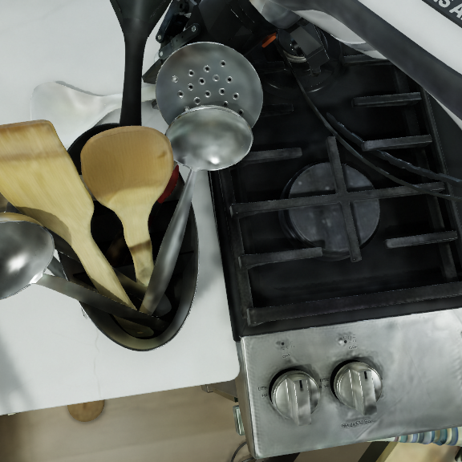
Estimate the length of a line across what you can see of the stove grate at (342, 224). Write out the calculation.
Real size ~ 25.8 cm
Opposite edges: (230, 243), (440, 208)
Size in pixels = sqrt((440 - 230)**2 + (243 - 208)**2) = 213 px
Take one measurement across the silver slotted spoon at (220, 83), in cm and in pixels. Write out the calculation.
Real size ~ 8.2 cm
Opposite edges: (155, 82), (261, 85)
Size in pixels = sqrt((261 - 155)**2 + (85 - 82)**2) = 106 px
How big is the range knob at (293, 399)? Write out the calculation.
Real size ~ 5.2 cm
Opposite edges: (286, 418), (304, 372)
Size in pixels = sqrt((304 - 286)**2 + (418 - 372)**2) = 49 px
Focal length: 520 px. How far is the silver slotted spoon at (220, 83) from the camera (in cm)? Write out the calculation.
Distance = focal length * real size / size in pixels = 520 * 8.2 / 106 = 40.2 cm
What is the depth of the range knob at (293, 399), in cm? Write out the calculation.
Distance = focal length * real size / size in pixels = 520 * 5.2 / 49 = 55.2 cm
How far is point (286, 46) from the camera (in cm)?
67.3
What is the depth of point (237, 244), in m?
0.585
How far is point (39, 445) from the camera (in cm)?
137.2
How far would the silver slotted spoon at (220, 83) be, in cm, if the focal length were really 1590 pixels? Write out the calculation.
Distance = focal length * real size / size in pixels = 1590 * 8.2 / 106 = 123.0 cm
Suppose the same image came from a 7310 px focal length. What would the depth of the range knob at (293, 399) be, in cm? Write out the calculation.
Distance = focal length * real size / size in pixels = 7310 * 5.2 / 49 = 775.8 cm
